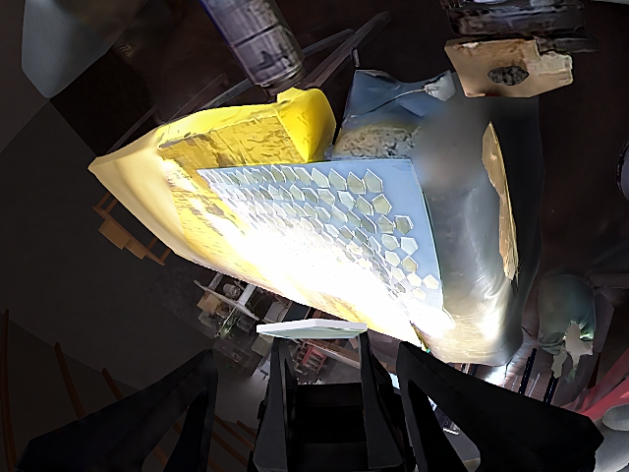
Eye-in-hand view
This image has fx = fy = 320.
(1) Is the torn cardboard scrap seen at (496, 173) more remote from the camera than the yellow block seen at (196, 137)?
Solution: no
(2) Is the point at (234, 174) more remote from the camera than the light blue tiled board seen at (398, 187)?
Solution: yes
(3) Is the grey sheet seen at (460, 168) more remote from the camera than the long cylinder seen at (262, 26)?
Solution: yes
